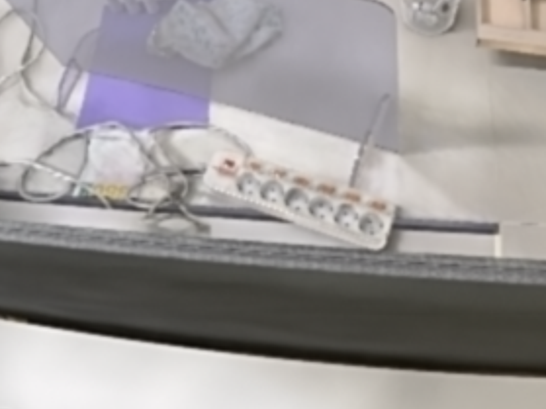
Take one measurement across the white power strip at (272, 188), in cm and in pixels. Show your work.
True size ~ 34.0 cm
Edge pixels: (197, 163), (391, 228)
Size in the image = sqrt((391 - 197)**2 + (228 - 163)**2) = 205 px
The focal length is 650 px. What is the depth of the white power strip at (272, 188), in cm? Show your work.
Depth = focal length * true size / size in the image = 650 * 34.0 / 205 = 107.8 cm
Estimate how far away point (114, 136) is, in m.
1.19
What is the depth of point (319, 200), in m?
1.02
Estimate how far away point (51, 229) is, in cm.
66.2
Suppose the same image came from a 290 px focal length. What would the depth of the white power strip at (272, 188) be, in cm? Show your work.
Depth = focal length * true size / size in the image = 290 * 34.0 / 205 = 48.1 cm
